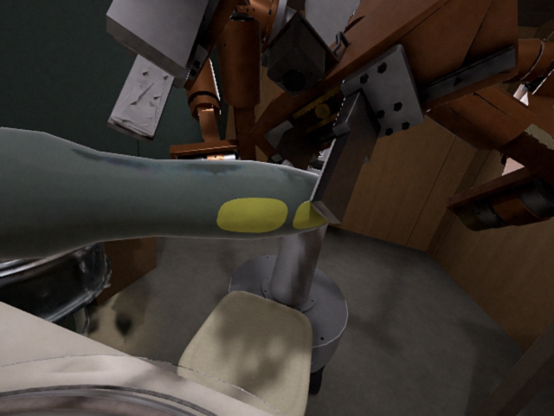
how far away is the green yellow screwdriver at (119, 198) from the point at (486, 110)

0.348 meters

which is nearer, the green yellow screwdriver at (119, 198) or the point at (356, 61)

the green yellow screwdriver at (119, 198)

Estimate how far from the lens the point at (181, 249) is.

1.592 meters

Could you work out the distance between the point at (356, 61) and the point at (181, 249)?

1.760 meters

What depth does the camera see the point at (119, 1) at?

0.042 meters

